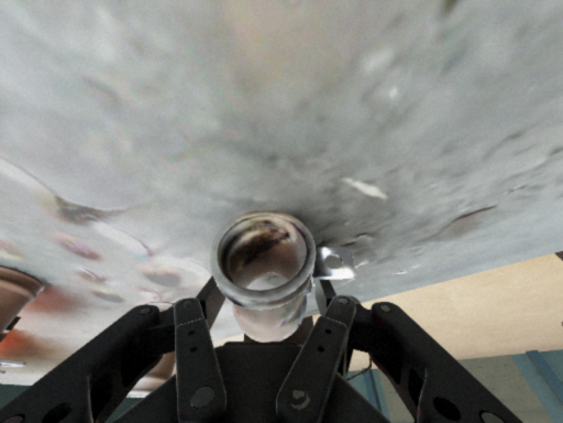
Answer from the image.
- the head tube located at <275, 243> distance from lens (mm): 143
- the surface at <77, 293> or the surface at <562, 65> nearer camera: surface at <562, 65>
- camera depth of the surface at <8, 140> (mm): 96
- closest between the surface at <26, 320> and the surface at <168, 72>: surface at <168, 72>
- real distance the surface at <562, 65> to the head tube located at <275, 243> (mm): 149
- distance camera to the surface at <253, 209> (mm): 129
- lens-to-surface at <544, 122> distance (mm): 91
